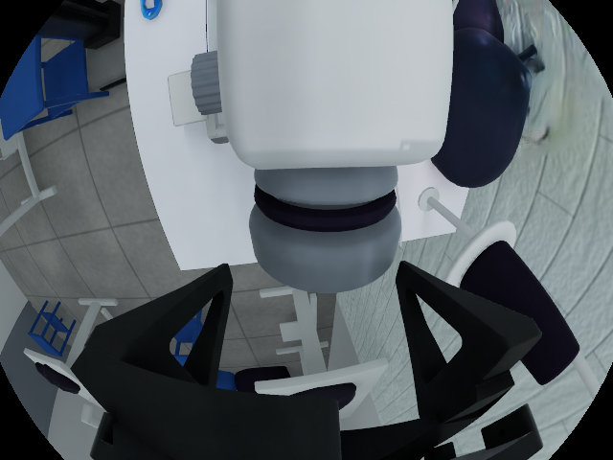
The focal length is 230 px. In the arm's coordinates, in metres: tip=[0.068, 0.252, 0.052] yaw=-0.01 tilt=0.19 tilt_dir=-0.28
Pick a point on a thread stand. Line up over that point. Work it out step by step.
Thread stand: at (478, 240)
Where the gripper would land: (294, 204)
Error right in the image: about 0.117 m
Error up in the image: about 0.004 m
Image right, in the arm's axes = (cos(yaw), sin(yaw)) = (cos(-0.01), sin(-0.01)) = (1.000, -0.010)
Image up, in the arm's axes = (-sin(yaw), cos(yaw)) = (0.010, 1.000)
Move = error right * image right + error up * image up = 0.117 * (1.000, -0.010) + 0.004 * (0.010, 1.000) = (0.117, 0.003) m
Target = tip + move = (0.068, 0.252) + (0.117, 0.003) = (0.185, 0.255) m
Distance to move = sqrt(0.117^2 + 0.003^2) = 0.117 m
Lined up already (within 0.02 m)? 0.117 >= 0.02, so no
